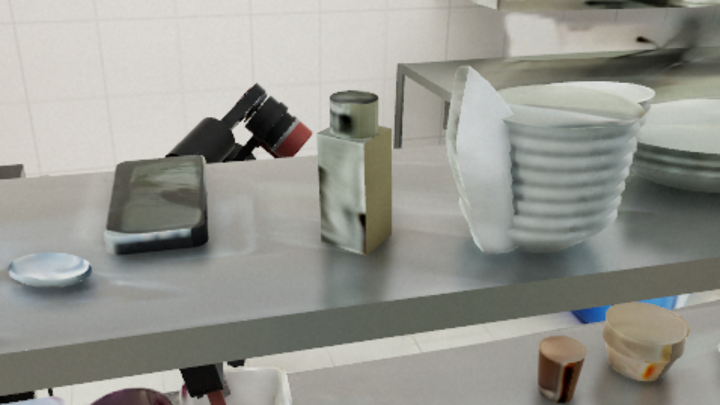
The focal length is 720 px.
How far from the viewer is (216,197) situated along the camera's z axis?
63.3cm

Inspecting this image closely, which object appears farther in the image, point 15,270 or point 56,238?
point 56,238

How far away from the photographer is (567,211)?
1.665ft

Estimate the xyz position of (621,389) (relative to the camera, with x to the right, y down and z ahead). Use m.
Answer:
(0.417, 0.298, 1.144)

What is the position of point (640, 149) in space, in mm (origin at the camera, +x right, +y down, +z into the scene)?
(252, -47, 651)

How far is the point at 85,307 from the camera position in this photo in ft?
1.511

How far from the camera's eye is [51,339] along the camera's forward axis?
0.427 m

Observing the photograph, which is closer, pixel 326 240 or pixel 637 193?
pixel 326 240

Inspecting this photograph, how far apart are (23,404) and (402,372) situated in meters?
0.581

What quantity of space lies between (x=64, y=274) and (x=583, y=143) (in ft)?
1.208

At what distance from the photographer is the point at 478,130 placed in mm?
486

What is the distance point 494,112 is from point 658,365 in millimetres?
805

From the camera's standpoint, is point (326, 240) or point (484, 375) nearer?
point (326, 240)

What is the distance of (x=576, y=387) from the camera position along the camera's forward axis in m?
1.144

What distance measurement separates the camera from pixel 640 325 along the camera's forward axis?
1161 millimetres

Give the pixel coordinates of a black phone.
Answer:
[151, 210]

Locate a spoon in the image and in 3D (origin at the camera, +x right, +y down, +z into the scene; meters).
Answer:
(20, 268), at (-0.238, 0.046, 0.497)

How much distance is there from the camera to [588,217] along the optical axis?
513 millimetres

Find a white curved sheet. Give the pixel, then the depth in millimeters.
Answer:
[481, 122], 490 millimeters

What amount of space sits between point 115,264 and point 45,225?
3.94 inches
